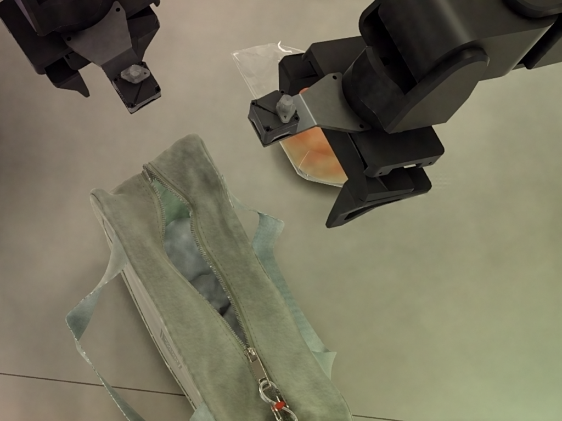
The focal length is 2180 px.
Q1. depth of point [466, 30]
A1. 4.6 feet from the camera.

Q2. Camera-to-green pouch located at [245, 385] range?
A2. 4.9 feet, roughly.

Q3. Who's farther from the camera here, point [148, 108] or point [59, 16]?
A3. My answer is point [148, 108].

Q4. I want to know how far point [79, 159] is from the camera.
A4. Depth: 5.6 feet.

